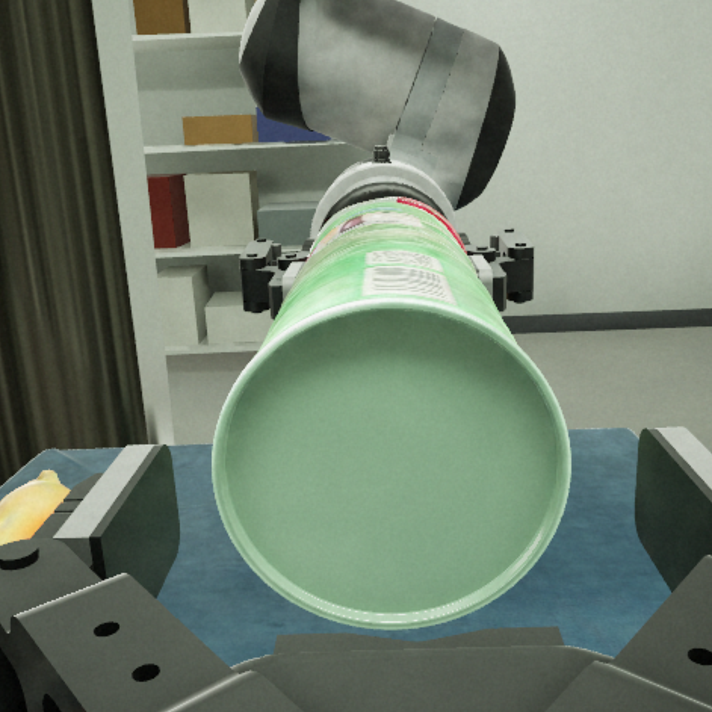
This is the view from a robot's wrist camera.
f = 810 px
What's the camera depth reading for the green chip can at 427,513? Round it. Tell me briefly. I'd estimate 16 centimeters.
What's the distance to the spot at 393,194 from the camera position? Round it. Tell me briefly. Maybe 42 centimeters.
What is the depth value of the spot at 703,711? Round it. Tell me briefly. Estimated at 6 centimeters.
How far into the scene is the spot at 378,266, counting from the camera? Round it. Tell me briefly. Approximately 19 centimeters.
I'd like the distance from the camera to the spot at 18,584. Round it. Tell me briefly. I'd say 10 centimeters.
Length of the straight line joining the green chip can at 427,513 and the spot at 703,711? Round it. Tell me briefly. About 10 centimeters, straight-line.
